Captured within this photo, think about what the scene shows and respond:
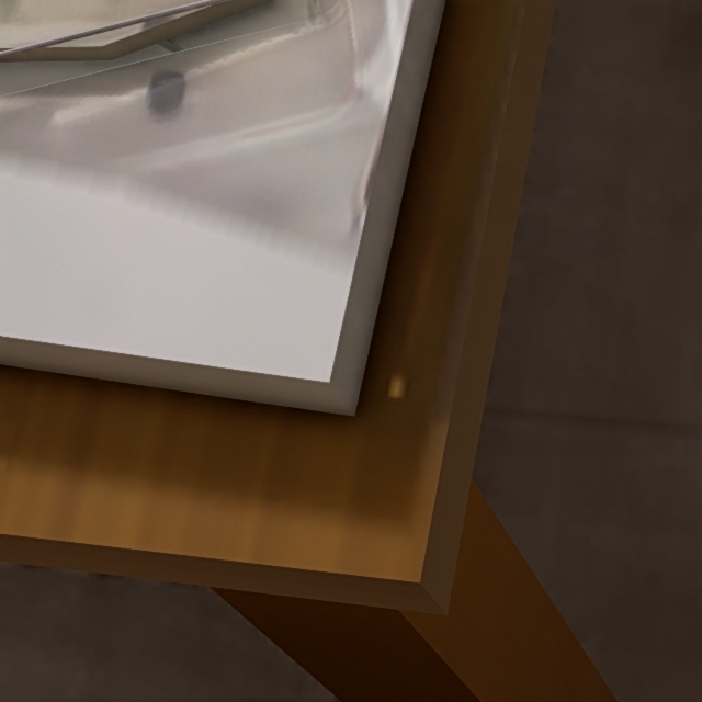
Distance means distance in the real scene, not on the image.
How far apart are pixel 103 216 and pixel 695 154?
0.852m

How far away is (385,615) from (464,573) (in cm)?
6.6

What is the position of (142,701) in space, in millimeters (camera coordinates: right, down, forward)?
(-119, 200, 1232)

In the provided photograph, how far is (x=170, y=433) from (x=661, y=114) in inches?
34.21

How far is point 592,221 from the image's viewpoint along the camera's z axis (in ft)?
4.173

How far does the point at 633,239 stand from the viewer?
49.63 inches

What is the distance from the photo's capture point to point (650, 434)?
47.73 inches

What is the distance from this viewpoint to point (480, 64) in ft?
1.563

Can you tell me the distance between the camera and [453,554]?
0.458 m

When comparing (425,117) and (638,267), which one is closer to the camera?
(425,117)

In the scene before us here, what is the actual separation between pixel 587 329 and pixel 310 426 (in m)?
0.806

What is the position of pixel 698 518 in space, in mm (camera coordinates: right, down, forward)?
(191, 92, 1187)

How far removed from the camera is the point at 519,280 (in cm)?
127.0

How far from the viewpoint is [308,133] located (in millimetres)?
457

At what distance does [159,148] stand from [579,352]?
79.7 centimetres

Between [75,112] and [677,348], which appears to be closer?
[75,112]

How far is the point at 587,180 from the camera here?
128.3 centimetres

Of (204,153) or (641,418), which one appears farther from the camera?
(641,418)

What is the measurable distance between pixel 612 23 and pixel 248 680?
17.88 inches

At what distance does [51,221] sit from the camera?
466mm

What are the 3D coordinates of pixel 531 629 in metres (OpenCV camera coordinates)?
(0.068, 0.104, 0.808)
